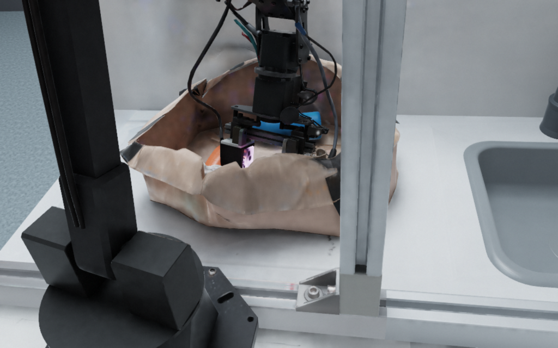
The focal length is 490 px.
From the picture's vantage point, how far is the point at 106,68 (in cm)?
24.0

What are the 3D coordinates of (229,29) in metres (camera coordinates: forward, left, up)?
(0.591, 0.061, 0.177)

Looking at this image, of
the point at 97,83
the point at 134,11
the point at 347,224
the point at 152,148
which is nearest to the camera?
the point at 97,83

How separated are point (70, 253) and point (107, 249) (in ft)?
0.10

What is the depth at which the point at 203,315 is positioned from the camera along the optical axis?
0.32m

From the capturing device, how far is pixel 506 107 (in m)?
0.60

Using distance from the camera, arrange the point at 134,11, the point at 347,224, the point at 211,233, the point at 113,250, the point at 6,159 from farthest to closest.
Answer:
the point at 6,159, the point at 134,11, the point at 211,233, the point at 347,224, the point at 113,250

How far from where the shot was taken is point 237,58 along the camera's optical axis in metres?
0.61

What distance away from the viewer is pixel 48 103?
0.746 ft

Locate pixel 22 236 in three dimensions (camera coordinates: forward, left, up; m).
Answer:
(0.286, 0.151, -0.037)

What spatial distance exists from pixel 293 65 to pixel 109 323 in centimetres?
29.2

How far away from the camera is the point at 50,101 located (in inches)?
8.86

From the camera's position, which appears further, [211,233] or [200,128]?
[200,128]

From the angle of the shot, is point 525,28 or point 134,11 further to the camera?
point 134,11

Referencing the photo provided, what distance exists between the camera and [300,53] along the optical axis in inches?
18.16

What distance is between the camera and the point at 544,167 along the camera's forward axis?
0.56 m

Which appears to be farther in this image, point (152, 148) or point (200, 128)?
point (200, 128)

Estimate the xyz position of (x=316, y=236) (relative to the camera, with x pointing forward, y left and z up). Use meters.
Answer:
(0.471, -0.036, -0.061)

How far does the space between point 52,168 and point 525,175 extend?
1.75 meters

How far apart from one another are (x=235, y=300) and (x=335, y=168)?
0.15 m

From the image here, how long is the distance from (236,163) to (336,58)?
0.24 meters

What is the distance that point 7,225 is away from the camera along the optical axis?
5.355 ft

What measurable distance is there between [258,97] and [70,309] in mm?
259
